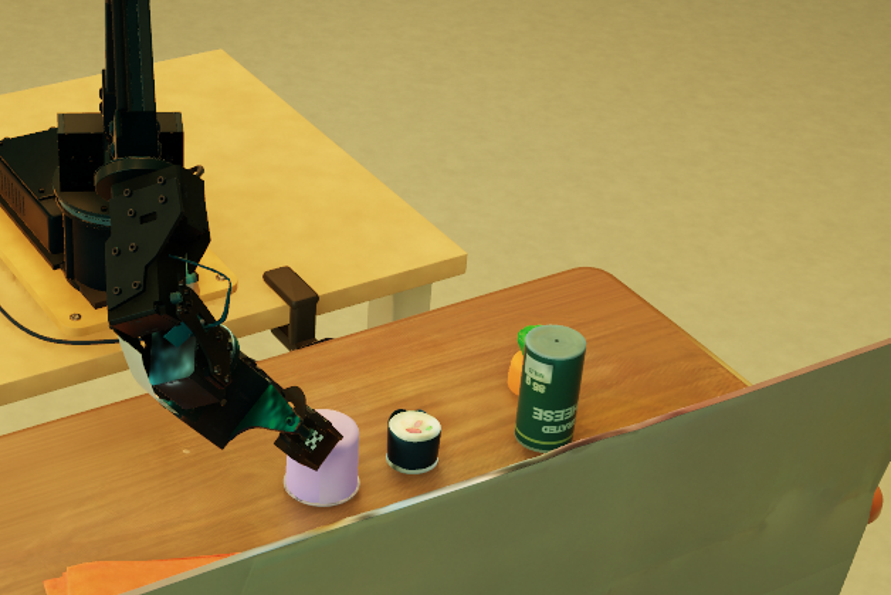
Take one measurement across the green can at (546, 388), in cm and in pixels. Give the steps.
Real size: about 4.0 cm
Edge pixels: (519, 385), (580, 392)
Size in pixels = sqrt((580 - 519)^2 + (392 - 385)^2) = 61 px
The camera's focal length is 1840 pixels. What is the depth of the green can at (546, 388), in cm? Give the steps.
Depth = focal length * real size / size in pixels = 1840 * 4.0 / 61 = 120.7 cm
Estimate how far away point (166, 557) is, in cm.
112.6
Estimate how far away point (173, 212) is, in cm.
100.1
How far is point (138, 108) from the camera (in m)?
1.046
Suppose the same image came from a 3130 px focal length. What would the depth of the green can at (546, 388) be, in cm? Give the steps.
Depth = focal length * real size / size in pixels = 3130 * 4.0 / 61 = 205.2 cm
